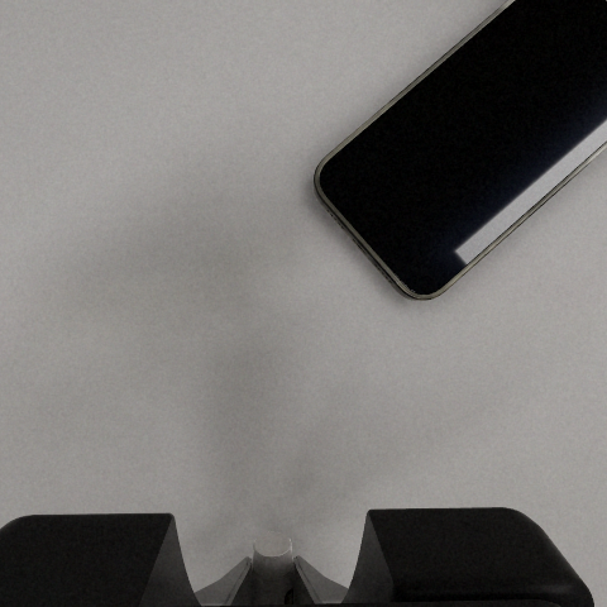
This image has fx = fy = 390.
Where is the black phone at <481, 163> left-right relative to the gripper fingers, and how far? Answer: It comes to 3.5 inches to the right.
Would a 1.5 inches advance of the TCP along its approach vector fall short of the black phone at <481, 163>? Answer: yes
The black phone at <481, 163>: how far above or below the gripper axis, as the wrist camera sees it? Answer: Nudge it 5.4 inches up.
